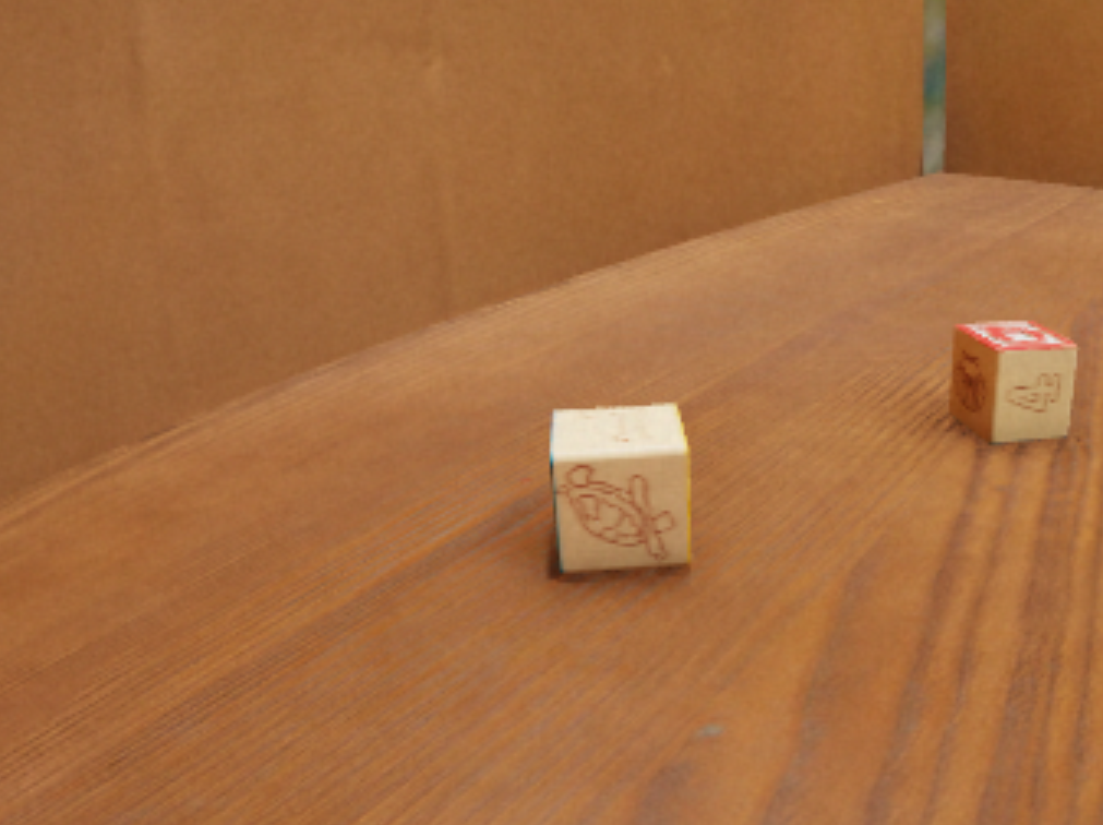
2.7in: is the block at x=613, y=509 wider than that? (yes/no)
no
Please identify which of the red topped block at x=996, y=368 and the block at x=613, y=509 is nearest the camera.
the block
